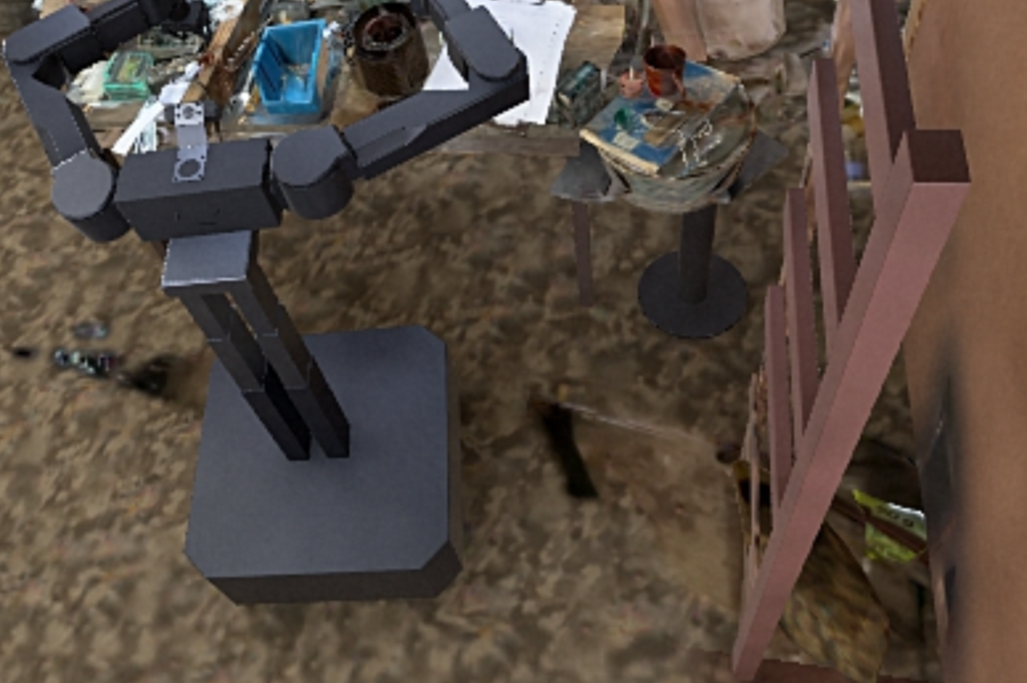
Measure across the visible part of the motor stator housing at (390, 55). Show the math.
Real span ≈ 21.3 cm
Edge pixels: (376, 5), (401, 94)
Span in the image = √((401 − 376)² + (94 − 5)²) = 92 px
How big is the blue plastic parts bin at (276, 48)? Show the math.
Real span ≈ 17.6 cm
Edge pixels: (251, 66), (328, 66)
Span in the image = 328 − 251 = 77 px
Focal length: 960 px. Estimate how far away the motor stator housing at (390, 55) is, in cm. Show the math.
Distance from the camera = focal length × real span / span in the image = 960 × 21.3 / 92 = 222.3 cm
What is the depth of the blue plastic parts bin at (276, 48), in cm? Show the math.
Distance from the camera = focal length × real span / span in the image = 960 × 17.6 / 77 = 219.4 cm
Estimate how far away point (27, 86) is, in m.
1.79
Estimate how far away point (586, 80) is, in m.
1.93
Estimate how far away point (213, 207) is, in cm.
161.5
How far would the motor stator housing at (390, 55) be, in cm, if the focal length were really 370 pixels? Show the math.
Distance from the camera = focal length × real span / span in the image = 370 × 21.3 / 92 = 85.7 cm
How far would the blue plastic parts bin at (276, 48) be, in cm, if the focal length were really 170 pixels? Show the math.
Distance from the camera = focal length × real span / span in the image = 170 × 17.6 / 77 = 38.9 cm
